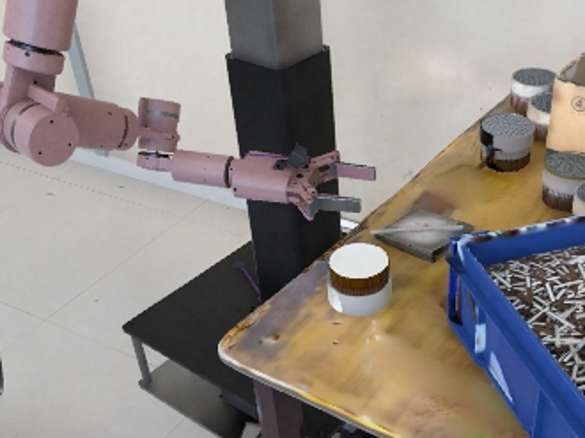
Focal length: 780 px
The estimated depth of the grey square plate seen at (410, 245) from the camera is 3.5 feet.
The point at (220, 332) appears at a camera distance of 5.5 feet.
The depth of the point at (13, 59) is 3.0 feet.
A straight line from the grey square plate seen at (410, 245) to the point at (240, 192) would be 0.8 feet long.
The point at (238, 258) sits 6.2 feet from the camera.
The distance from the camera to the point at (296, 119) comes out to 4.6 feet.
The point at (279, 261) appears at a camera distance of 5.2 feet.
